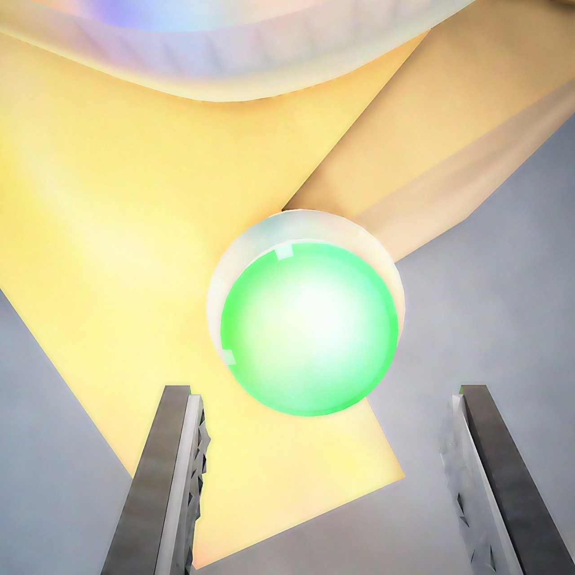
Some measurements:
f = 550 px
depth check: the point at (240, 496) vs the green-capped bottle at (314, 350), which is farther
the point at (240, 496)
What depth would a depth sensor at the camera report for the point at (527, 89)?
27 cm
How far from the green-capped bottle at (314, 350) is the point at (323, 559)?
92 cm
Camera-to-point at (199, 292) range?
28 cm
